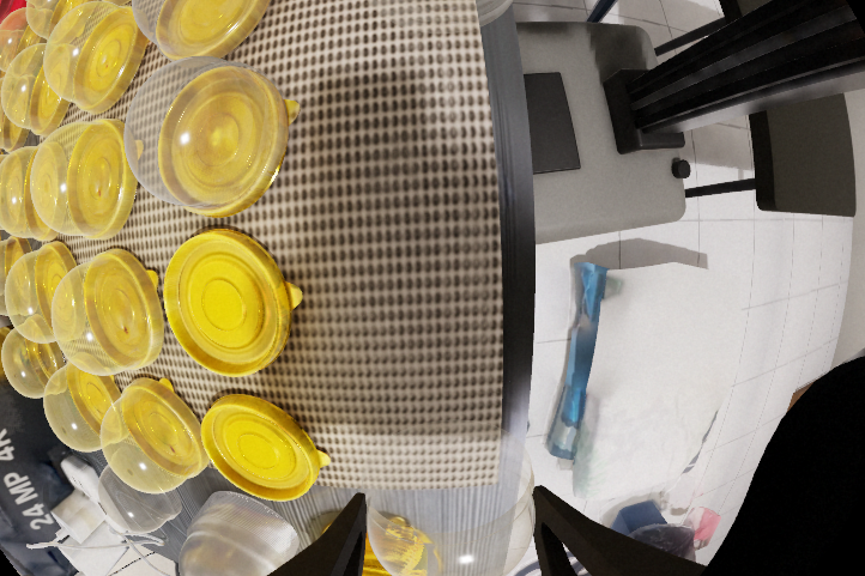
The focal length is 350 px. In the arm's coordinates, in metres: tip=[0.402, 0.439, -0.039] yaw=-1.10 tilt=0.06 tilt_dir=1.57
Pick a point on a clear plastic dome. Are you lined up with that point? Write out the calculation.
Clear plastic dome: pixel (234, 119)
Spot straight below the gripper: (447, 437)
Error right in the image: about -0.075 m
Error up in the image: about 0.137 m
Image right, in the arm's axes = (cos(yaw), sin(yaw)) = (cos(-1.10), sin(-1.10)) = (0.454, -0.891)
Image up, in the arm's axes = (-sin(yaw), cos(yaw)) = (0.891, 0.454)
Move = error right * image right + error up * image up = -0.075 * (0.454, -0.891) + 0.137 * (0.891, 0.454) = (0.088, 0.129) m
Goal = tip + move = (0.402, 0.439) + (0.088, 0.129) = (0.490, 0.568) m
Distance to move = sqrt(0.088^2 + 0.129^2) = 0.156 m
Lined up (within 0.02 m)? 0.156 >= 0.02, so no
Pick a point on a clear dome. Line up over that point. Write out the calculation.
Clear dome: pixel (107, 65)
Spot straight below the gripper: (447, 437)
Error right in the image: about -0.174 m
Error up in the image: about 0.190 m
Image right, in the arm's axes = (cos(yaw), sin(yaw)) = (cos(-1.10), sin(-1.10)) = (0.454, -0.891)
Image up, in the arm's axes = (-sin(yaw), cos(yaw)) = (0.891, 0.454)
Move = error right * image right + error up * image up = -0.174 * (0.454, -0.891) + 0.190 * (0.891, 0.454) = (0.090, 0.241) m
Goal = tip + move = (0.402, 0.439) + (0.090, 0.241) = (0.492, 0.680) m
Distance to move = sqrt(0.090^2 + 0.241^2) = 0.257 m
Lined up already (within 0.02 m)? 0.257 >= 0.02, so no
